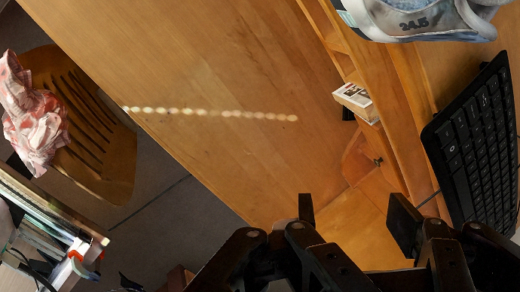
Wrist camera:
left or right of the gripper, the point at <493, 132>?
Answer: Right, judging by the image.
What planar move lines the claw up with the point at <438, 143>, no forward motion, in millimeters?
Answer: Move 111 mm right and 19 mm up to align with the point at <438, 143>.
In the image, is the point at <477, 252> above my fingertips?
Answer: No.
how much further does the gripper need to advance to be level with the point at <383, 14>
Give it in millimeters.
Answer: Still 10 mm.
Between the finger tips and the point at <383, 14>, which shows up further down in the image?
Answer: In the image, the finger tips appear further down.
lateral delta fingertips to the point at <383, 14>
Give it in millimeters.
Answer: 17 mm right to line up with the point at <383, 14>.
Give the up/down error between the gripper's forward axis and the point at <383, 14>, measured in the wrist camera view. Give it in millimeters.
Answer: Around 109 mm up, I think.
